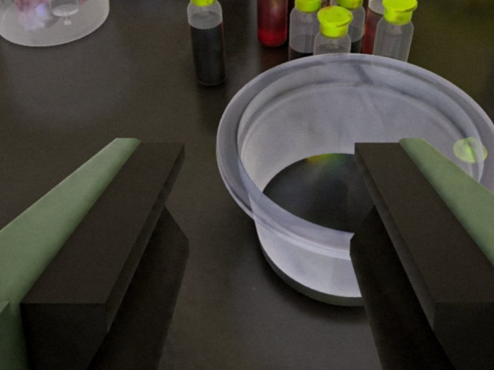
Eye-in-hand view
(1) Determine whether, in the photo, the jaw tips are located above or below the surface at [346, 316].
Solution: above
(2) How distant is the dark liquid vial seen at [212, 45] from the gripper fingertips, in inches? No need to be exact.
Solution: 8 in
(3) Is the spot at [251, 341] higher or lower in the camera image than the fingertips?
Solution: lower
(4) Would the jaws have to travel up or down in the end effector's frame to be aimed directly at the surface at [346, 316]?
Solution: down
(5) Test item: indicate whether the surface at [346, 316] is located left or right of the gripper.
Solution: right
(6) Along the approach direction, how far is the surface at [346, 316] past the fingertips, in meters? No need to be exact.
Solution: 0.10 m
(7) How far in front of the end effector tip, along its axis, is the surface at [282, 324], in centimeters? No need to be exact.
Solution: 10 cm
